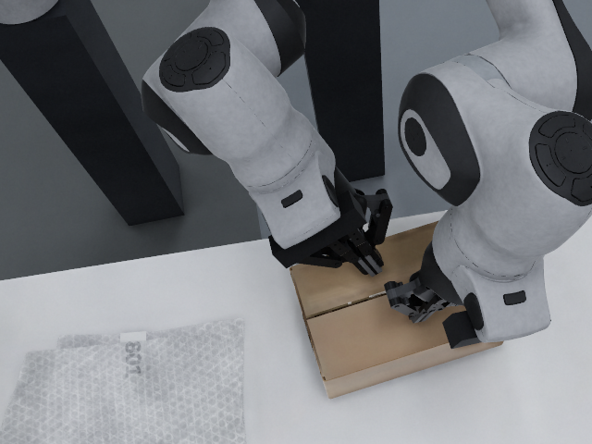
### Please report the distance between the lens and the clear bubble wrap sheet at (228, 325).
about 100.7 cm

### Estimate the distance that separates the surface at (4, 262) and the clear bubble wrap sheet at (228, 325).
about 114.6 cm

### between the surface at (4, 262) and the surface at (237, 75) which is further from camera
the surface at (4, 262)

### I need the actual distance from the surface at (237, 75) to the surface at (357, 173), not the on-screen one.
about 125.8 cm

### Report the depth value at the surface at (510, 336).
about 66.8 cm

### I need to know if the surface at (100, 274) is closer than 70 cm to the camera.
no

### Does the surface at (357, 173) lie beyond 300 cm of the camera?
no

